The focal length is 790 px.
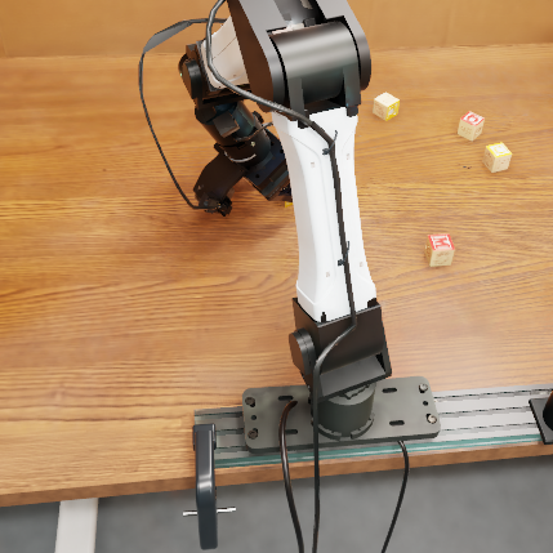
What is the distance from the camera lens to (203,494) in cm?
78.7

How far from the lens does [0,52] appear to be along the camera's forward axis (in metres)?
1.407

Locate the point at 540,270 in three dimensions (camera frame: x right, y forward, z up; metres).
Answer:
(0.350, 1.031, 0.009)

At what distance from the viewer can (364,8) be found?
1337 millimetres

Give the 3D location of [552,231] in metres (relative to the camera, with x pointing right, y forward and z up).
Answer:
(0.385, 1.080, 0.063)

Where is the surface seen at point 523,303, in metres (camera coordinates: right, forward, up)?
(0.314, 0.992, -0.034)

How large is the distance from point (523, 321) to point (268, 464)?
36.7 cm

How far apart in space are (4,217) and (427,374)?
23.54 inches

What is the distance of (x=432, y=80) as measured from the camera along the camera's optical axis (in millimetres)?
1324

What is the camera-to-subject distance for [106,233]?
106.0 cm

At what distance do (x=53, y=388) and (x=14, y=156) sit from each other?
424 millimetres

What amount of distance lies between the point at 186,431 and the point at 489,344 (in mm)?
370

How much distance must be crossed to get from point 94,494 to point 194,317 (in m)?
0.231

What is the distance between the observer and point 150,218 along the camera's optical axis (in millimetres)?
1082

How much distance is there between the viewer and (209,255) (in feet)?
3.402

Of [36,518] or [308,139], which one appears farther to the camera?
[36,518]

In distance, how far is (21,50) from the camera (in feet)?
4.604

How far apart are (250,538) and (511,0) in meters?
1.108

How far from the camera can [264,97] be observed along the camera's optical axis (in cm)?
63.9
